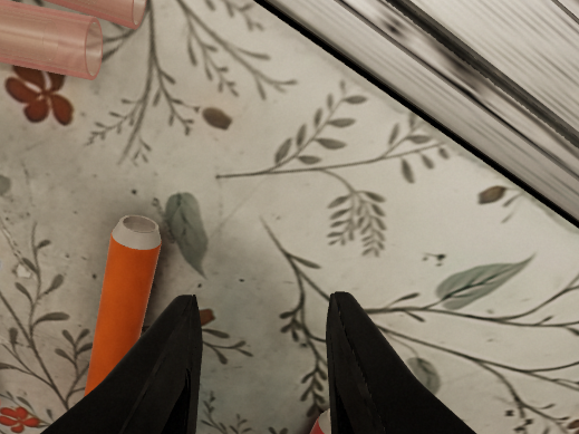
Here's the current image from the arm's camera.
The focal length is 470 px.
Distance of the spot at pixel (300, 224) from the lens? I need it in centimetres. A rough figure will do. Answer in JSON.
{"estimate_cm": 15}
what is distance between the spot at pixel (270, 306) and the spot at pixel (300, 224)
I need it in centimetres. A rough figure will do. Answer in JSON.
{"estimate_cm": 3}
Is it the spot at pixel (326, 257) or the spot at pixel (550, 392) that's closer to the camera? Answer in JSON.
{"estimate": "spot at pixel (326, 257)"}
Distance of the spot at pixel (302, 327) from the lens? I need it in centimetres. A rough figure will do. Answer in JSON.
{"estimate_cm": 17}
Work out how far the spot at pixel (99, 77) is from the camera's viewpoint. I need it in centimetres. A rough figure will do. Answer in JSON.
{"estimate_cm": 13}
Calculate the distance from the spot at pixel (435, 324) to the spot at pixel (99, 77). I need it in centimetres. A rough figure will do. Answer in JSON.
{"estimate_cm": 14}
